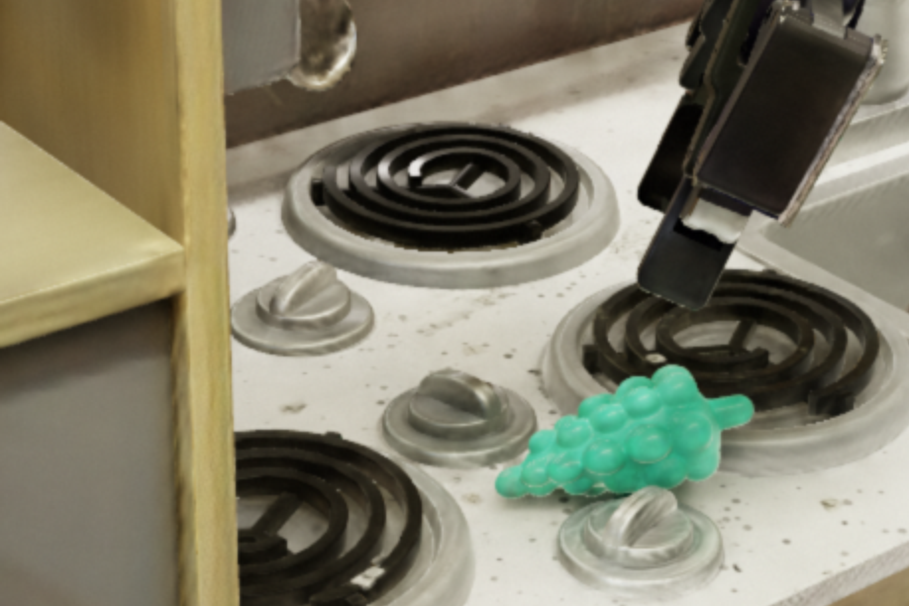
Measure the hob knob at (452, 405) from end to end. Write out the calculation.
True span ≈ 3.4 cm
Edge pixels: (416, 393), (504, 423)
Apparent span = √((504 - 416)² + (423 - 393)²) = 93 px
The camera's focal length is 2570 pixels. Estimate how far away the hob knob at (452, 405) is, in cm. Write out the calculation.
Distance from the camera = focal length × true span / apparent span = 2570 × 3.4 / 93 = 94.0 cm
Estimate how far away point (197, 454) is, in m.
0.618
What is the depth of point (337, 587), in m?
0.763
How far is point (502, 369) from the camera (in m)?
0.923
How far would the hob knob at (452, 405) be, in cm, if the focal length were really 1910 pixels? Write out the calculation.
Distance from the camera = focal length × true span / apparent span = 1910 × 3.4 / 93 = 69.8 cm
